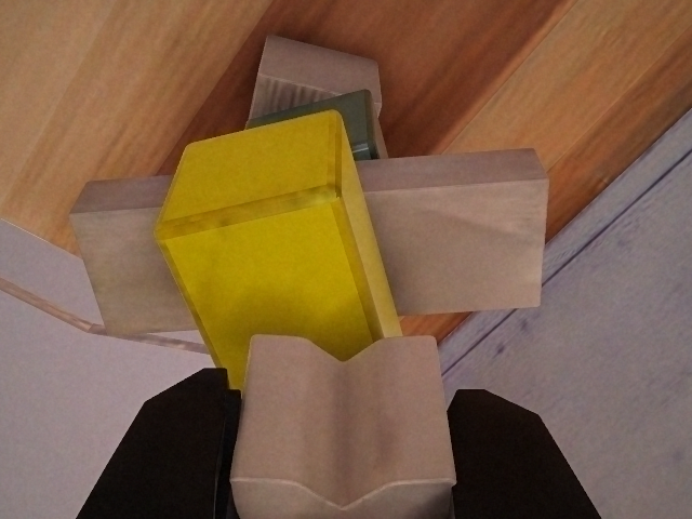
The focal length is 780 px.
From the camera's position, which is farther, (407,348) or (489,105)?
(489,105)

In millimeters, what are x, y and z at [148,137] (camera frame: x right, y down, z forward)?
(-55, -34, 215)

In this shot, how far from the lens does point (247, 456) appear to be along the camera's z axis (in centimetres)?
8.6

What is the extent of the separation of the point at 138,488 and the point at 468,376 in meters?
0.16

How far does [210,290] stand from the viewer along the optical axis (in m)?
0.12

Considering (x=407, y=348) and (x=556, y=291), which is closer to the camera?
(x=407, y=348)

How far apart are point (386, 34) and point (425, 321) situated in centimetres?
9.6

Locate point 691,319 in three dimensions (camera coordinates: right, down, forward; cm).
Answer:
(7.7, 1.3, 17.2)

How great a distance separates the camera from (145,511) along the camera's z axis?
78 mm

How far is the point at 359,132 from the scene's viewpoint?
15.7 centimetres

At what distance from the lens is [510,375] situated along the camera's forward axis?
8.51 inches

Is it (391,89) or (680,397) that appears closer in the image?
(680,397)

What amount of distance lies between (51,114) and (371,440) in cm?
15.8

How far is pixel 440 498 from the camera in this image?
85mm

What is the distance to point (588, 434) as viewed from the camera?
0.591 feet

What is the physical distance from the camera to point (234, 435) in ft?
0.29

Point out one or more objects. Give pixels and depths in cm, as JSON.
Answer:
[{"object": "wooden block", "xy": [290, 66], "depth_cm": 18.3}]

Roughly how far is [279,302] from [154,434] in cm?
3.7
